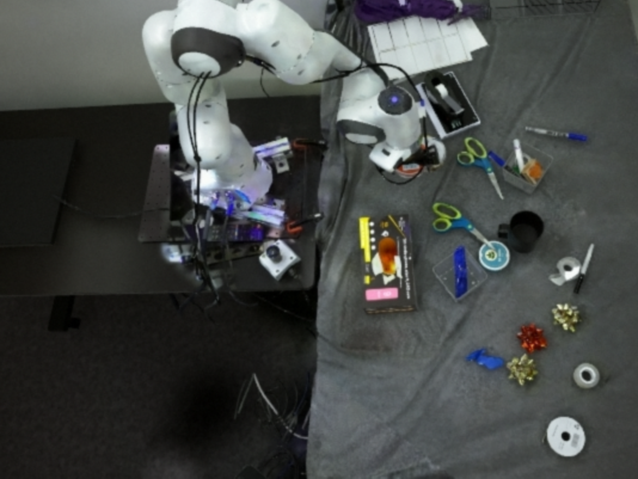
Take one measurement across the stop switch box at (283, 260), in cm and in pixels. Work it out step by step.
Actual span ≈ 8.1 cm
Edge pixels: (271, 273), (293, 250)
Span in the image = √((293 − 271)² + (273 − 250)²) = 32 px
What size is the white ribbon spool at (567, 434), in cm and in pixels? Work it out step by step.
Actual span ≈ 8.2 cm
Edge pixels: (553, 450), (577, 423)
Span in the image = √((577 − 553)² + (450 − 423)²) = 36 px
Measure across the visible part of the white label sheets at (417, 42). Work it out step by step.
Actual span ≈ 27.8 cm
Edge pixels: (375, 53), (463, 32)
Span in the image = √((463 − 375)² + (53 − 32)²) = 90 px
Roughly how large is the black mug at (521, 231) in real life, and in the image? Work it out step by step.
Actual span ≈ 11.0 cm
Edge pixels: (509, 246), (537, 213)
Span in the image = √((537 − 509)² + (246 − 213)²) = 43 px
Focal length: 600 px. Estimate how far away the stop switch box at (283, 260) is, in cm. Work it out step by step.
Depth = focal length × actual span / span in the image = 600 × 8.1 / 32 = 151.9 cm
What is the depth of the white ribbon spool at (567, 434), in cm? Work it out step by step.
Depth = focal length × actual span / span in the image = 600 × 8.2 / 36 = 136.7 cm
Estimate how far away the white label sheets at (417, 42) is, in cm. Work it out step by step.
Depth = focal length × actual span / span in the image = 600 × 27.8 / 90 = 185.3 cm
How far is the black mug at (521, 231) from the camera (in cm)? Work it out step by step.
Depth = focal length × actual span / span in the image = 600 × 11.0 / 43 = 153.5 cm
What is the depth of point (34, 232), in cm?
169.7
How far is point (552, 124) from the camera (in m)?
1.692
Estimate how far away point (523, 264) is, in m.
1.537
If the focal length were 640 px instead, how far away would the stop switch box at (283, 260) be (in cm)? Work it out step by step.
Depth = focal length × actual span / span in the image = 640 × 8.1 / 32 = 162.0 cm
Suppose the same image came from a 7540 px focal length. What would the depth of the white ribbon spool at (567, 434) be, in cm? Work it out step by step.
Depth = focal length × actual span / span in the image = 7540 × 8.2 / 36 = 1717.4 cm
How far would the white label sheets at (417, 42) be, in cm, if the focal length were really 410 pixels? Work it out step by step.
Depth = focal length × actual span / span in the image = 410 × 27.8 / 90 = 126.6 cm
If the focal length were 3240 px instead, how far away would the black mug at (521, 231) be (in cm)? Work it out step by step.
Depth = focal length × actual span / span in the image = 3240 × 11.0 / 43 = 828.8 cm
